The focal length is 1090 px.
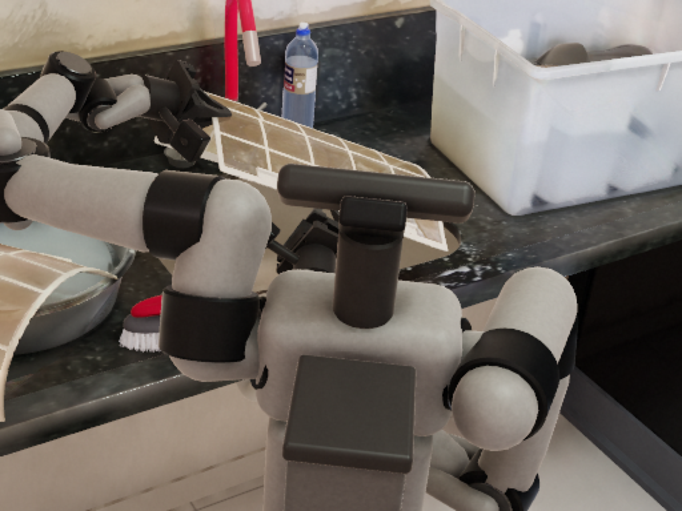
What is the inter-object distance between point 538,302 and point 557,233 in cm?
74.0

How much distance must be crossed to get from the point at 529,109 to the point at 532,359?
79.1cm

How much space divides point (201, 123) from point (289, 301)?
53.4cm

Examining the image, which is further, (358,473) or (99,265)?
(99,265)

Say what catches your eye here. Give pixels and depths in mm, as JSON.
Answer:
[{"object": "clear plastic bottle", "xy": [307, 61], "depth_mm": 1918}]

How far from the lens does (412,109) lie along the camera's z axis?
2.178 m

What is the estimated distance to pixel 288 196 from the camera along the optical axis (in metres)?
0.983

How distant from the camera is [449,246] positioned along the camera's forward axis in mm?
1848

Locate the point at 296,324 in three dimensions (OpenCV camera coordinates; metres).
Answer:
(-0.042, 0.065, 1.033)

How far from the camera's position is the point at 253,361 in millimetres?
1061

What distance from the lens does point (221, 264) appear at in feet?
3.382

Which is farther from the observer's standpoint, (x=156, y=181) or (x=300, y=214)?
(x=300, y=214)

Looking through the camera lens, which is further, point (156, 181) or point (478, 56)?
point (478, 56)

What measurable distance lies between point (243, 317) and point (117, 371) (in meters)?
0.420

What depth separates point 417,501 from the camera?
112.7 cm

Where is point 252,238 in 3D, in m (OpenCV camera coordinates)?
(-0.084, -0.016, 1.036)

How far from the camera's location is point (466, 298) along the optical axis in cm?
164.5

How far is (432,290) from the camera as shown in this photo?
1.086 metres
